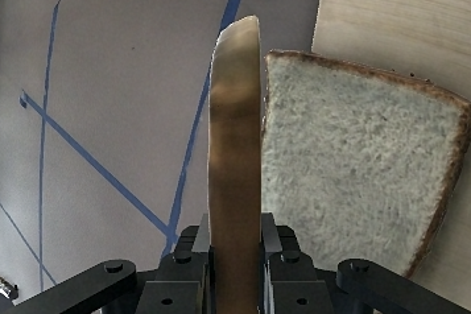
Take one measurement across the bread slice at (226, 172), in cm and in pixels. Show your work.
Physical size ≈ 1.6 cm
Edge pixels: (207, 172), (261, 172)
Size in pixels = 261 − 207 = 54 px
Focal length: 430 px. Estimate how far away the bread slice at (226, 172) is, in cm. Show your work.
Depth = focal length × physical size ÷ size in pixels = 430 × 1.6 ÷ 54 = 12.7 cm
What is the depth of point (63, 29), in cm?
39.6
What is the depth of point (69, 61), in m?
0.40
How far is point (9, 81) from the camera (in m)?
0.53
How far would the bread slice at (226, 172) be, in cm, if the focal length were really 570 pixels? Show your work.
Depth = focal length × physical size ÷ size in pixels = 570 × 1.6 ÷ 54 = 16.9 cm
